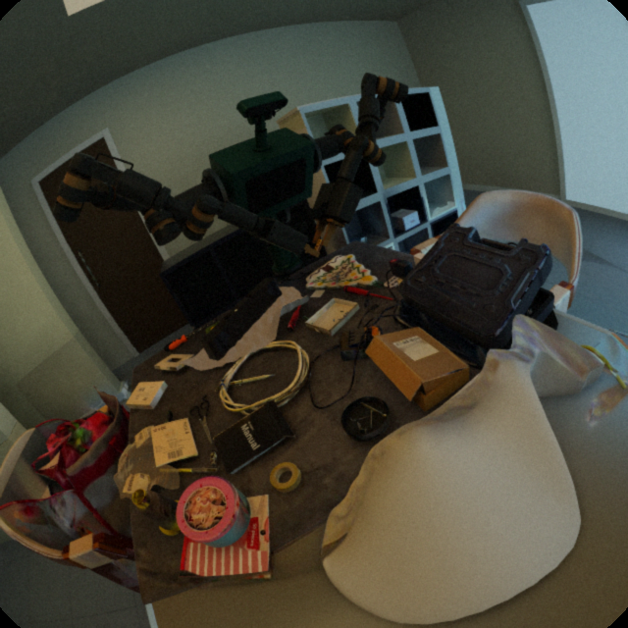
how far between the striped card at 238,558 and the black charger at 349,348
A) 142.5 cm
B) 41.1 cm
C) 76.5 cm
B) 41.1 cm
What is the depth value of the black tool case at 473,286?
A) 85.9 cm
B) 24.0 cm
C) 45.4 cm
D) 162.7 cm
C) 45.4 cm
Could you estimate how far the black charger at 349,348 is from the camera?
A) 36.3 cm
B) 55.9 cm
B) 55.9 cm
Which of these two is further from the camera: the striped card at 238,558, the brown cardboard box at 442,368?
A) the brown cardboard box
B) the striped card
A) the brown cardboard box
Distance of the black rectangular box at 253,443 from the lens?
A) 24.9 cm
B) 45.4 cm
B) 45.4 cm
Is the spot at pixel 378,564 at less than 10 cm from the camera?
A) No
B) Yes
A) No
